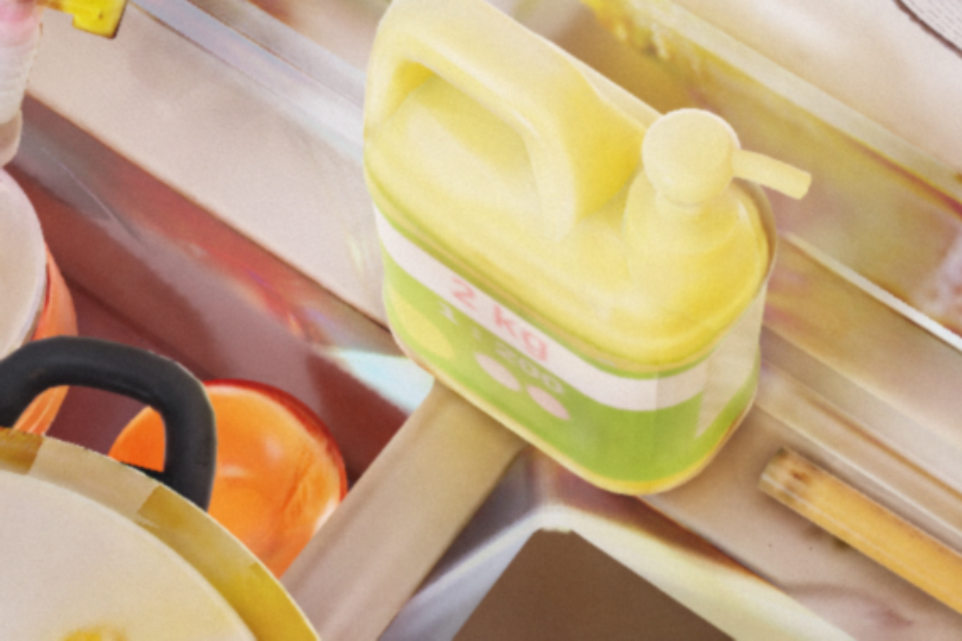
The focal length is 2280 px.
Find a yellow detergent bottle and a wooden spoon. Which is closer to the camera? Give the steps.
Yellow detergent bottle: at (492, 291), depth ≈ 80.9 cm
Wooden spoon: at (851, 523), depth ≈ 89.5 cm
Comparison: 80.9 < 89.5
Answer: yellow detergent bottle
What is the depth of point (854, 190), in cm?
84.4
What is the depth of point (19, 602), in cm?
67.1
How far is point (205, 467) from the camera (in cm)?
74.7
